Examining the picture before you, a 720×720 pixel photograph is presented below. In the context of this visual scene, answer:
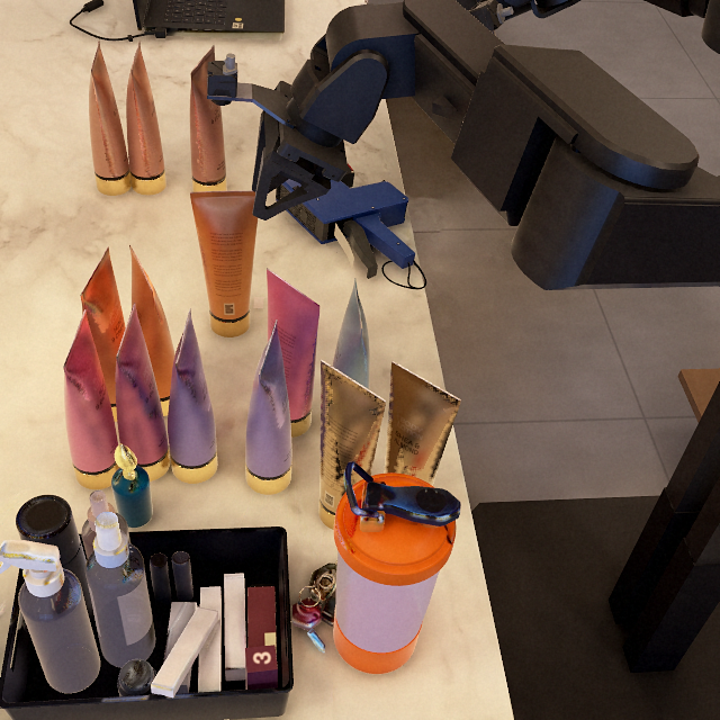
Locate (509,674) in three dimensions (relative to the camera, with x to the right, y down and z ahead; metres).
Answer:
(0.259, 0.547, 1.671)

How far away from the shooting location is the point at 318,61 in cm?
83.1

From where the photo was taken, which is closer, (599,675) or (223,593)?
(223,593)

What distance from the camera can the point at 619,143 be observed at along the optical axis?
59.0 centimetres

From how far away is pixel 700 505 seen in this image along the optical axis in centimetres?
149.7

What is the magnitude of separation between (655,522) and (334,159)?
3.251ft

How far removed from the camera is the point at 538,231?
2.078 feet

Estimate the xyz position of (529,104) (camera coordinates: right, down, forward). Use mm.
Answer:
(113, -171, 641)

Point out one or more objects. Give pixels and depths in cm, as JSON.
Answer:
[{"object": "blue labeling gun", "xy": [380, 201], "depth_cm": 128.2}, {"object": "pink lotion tube", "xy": [142, 417], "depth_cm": 91.5}, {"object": "trigger spray bottle", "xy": [60, 635], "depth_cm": 75.3}, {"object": "orange lotion tube", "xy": [219, 245], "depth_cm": 105.1}, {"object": "clear spray bottle", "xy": [111, 595], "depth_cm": 76.0}]

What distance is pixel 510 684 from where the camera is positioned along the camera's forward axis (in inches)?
65.28

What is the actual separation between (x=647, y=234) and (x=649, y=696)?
4.210 ft

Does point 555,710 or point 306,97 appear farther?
point 555,710

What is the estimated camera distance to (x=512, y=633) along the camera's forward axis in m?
1.73

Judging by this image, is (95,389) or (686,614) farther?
(686,614)

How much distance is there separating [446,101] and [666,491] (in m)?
0.98

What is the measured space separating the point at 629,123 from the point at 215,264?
0.56m

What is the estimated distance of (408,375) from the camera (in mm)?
857

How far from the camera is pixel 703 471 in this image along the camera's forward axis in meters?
1.43
